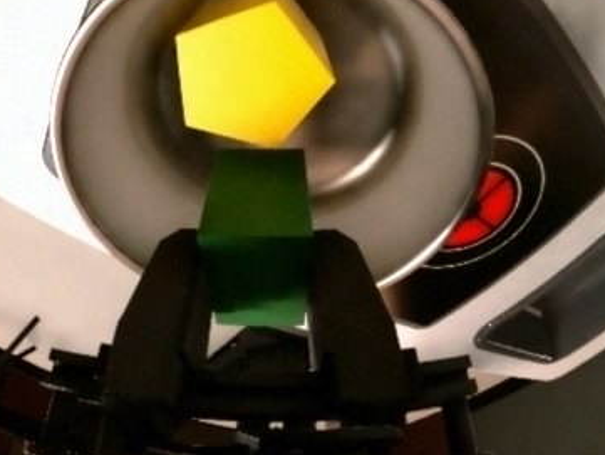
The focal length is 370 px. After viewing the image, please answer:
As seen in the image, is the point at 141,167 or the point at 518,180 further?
the point at 518,180

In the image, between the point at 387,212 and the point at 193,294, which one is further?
the point at 387,212

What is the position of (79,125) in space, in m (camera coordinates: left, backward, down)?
(0.062, -0.088, -0.026)

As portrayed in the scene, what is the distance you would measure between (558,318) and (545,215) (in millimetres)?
321

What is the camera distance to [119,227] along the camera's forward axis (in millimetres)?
114

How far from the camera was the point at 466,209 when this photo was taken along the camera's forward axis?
10.4 cm

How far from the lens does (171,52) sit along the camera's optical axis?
0.11 metres

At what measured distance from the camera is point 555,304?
1.341 ft

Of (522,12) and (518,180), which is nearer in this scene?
(522,12)

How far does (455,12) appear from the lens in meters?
0.11

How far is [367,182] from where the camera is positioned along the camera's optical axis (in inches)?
6.04

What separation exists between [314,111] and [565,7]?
117 mm

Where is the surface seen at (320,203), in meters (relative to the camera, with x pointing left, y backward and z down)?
(-0.008, -0.162, -0.010)

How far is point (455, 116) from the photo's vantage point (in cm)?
9.9

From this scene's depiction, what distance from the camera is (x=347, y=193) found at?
15.8cm

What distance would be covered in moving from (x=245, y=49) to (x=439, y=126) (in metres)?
0.07

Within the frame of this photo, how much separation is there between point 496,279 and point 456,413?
0.605ft

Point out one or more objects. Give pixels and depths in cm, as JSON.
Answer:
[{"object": "green block", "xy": [250, 242], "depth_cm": 8.3}, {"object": "yellow block", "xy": [279, 64], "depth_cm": 8.1}]
